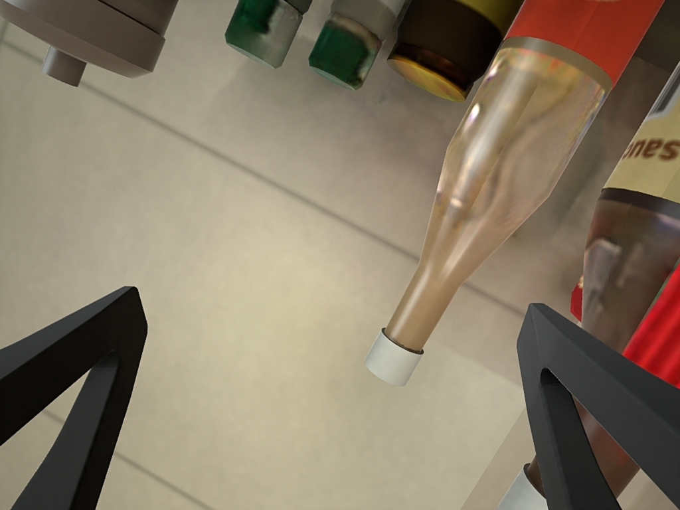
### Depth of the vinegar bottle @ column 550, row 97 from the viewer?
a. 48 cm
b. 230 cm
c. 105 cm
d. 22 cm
d.

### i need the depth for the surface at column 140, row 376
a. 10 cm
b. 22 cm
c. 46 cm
c.

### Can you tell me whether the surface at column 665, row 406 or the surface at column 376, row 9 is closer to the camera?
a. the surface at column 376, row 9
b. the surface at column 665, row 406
b.

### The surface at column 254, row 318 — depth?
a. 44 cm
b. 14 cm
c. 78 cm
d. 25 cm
a.

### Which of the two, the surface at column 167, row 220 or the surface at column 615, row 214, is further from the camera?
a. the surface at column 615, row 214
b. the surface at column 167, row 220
b.

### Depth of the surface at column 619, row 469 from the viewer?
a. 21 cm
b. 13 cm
a.

